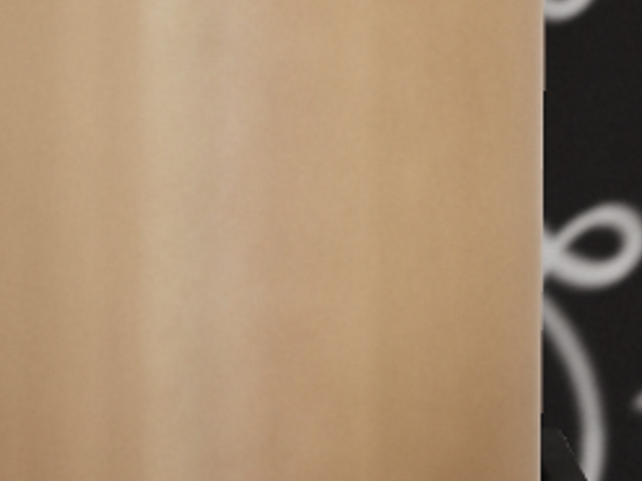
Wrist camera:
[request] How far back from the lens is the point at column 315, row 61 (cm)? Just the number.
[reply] 12.8
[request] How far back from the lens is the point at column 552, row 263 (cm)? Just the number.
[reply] 34.8
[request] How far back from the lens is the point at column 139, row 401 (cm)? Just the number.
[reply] 12.7
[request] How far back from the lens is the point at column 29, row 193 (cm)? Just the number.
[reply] 12.8
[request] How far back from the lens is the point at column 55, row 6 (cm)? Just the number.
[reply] 12.6
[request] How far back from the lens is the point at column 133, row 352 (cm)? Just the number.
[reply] 12.7
